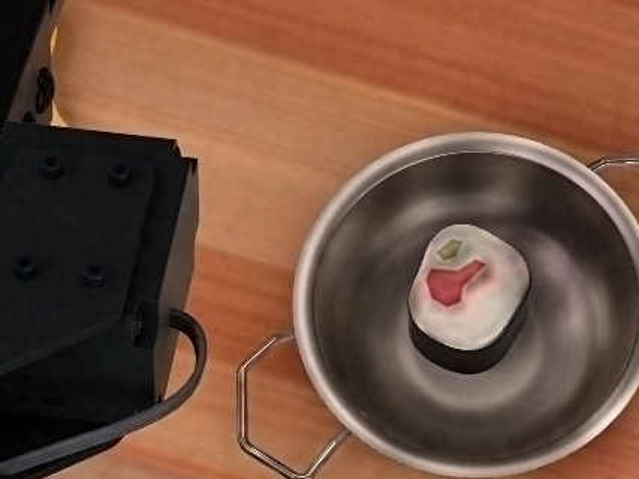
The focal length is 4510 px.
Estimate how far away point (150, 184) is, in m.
0.785
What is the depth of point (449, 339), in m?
1.171
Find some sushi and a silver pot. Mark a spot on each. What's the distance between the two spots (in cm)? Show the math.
Sushi: pixel (443, 304), depth ≈ 117.5 cm
Silver pot: pixel (364, 333), depth ≈ 119.2 cm
Difference in the image plane ≈ 2.3 cm
Depth difference = 119.2 − 117.5 = 1.7 cm
Distance = √(difference in the image plane² + depth difference²) = √(2.3² + 1.7²) = 2.9 cm
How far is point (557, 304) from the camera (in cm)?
120.0
